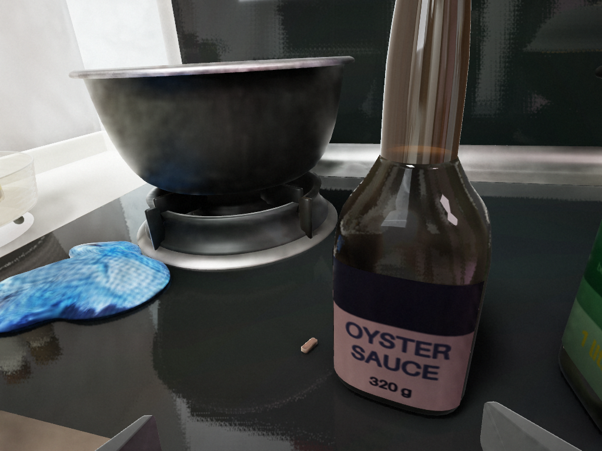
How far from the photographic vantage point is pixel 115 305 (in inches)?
10.49

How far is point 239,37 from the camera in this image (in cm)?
54.3

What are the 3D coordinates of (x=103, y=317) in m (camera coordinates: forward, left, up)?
(0.263, 0.143, -0.067)

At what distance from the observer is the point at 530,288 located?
273mm

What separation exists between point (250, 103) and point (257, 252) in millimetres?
128

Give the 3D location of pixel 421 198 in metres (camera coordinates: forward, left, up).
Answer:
(0.140, -0.047, 0.010)

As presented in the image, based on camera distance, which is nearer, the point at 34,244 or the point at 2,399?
the point at 2,399

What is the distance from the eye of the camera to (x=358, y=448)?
168 mm

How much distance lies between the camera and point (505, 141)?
51.2 centimetres

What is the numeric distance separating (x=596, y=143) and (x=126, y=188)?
663mm

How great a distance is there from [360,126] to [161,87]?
360 millimetres

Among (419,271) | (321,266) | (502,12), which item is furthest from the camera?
(502,12)

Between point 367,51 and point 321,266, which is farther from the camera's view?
point 367,51

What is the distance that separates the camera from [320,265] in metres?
0.32

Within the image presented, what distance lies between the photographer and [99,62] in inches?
28.71

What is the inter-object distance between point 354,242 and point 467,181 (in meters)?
0.05

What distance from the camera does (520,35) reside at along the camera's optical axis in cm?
45.6

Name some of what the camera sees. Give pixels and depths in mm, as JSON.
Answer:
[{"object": "metal basin", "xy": [176, 128], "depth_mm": 267}, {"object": "oyster sauce bottle", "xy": [412, 198], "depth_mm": 141}, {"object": "blue cloth", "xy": [79, 296], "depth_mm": 272}]
